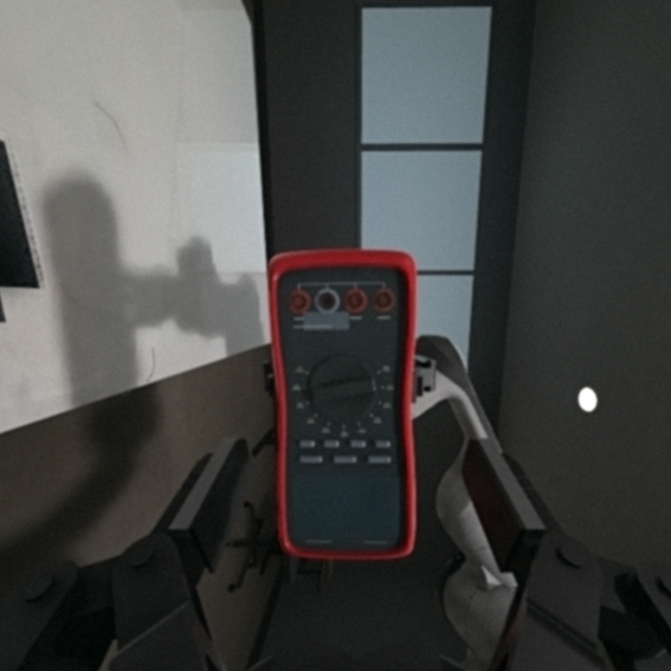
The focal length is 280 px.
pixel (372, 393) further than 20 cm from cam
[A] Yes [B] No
B
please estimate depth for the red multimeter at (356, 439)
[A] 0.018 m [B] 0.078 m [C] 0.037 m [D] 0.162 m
D
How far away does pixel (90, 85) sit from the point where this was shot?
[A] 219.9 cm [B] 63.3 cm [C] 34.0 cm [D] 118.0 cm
C
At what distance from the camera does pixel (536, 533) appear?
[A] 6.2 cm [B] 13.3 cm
A
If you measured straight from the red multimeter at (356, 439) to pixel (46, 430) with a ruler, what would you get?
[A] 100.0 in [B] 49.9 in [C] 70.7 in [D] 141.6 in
B
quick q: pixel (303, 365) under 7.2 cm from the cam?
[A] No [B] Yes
A
